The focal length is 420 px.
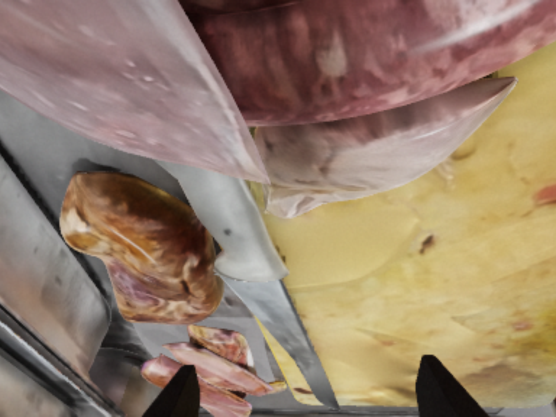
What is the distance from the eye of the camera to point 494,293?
11.98 inches

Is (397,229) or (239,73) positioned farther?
(397,229)

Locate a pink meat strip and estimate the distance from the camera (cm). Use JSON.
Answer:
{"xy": [209, 372], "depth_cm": 41.6}

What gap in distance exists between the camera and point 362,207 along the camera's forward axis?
0.251 metres

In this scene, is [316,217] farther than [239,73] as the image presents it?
Yes

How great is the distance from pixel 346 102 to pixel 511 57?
0.193 ft

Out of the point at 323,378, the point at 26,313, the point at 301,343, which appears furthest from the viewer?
the point at 323,378

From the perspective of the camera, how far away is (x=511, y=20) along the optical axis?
0.426 feet

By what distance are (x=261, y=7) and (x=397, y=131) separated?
72 mm

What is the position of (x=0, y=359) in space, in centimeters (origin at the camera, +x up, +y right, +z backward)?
(-8.9, -16.3, -25.7)

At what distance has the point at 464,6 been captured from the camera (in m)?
0.131

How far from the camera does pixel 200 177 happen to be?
0.715 feet

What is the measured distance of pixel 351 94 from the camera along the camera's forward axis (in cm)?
15.3

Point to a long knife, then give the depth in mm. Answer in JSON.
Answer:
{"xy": [238, 223], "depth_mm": 243}

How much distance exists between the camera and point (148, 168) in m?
0.267

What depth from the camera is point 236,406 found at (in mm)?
466

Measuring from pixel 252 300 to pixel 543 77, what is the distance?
0.785ft

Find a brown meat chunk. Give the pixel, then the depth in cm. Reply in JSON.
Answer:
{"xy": [157, 255], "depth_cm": 26.6}

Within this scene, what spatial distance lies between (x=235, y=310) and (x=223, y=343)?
0.115ft

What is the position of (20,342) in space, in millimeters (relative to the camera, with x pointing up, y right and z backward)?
(-77, -148, -251)
